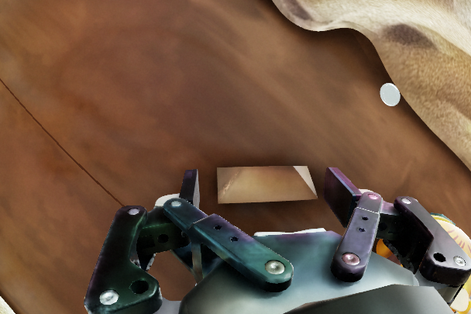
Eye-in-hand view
Operator: If I'm the end effector, what's the offset to the glass bead near (386, 94) from my fingertips in millimeters?
Robot: 101 mm to the right; 55 mm up; 23 mm forward
Operator: the depth at the point at (410, 169) in millimeters?
Robot: approx. 188 mm
Operator: For the fingers to point straight at the point at (319, 63), how much horizontal and vertical travel is needed in millimeters?
Robot: 49 mm to the right; 73 mm up
